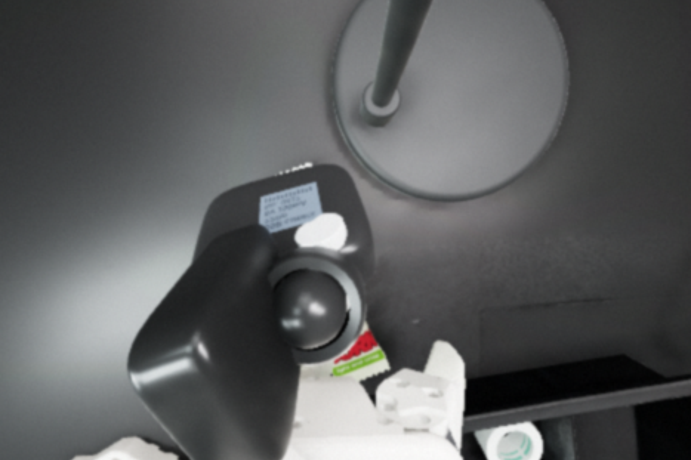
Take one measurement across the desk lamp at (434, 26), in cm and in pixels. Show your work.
Actual span ~ 14.0 cm
Opposite edges: (343, 26), (557, 26)
Apparent span = 557 - 343 = 214 px
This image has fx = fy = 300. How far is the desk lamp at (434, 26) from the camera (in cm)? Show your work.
Depth = focal length * actual span / apparent span = 300 * 14.0 / 214 = 19.6 cm
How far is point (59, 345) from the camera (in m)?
0.22
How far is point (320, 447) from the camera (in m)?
0.07
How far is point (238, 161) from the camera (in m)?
0.21
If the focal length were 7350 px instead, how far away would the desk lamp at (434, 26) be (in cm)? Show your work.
Depth = focal length * actual span / apparent span = 7350 * 14.0 / 214 = 480.8 cm
